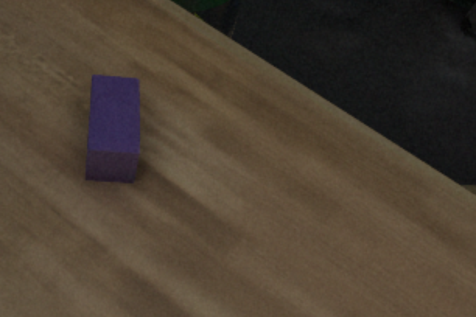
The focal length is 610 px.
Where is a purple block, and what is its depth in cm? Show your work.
Position in the image: (123, 106)
Edge pixels: (111, 181), (118, 76)
Span in the image = √((118 - 111)² + (181 - 76)²) = 105 px
True span ≈ 8.5 cm
Distance = focal length × true span / span in the image = 610 × 8.5 / 105 = 49.4 cm
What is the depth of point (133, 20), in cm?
58.0
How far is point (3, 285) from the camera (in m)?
0.401
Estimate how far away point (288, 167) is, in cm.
50.1
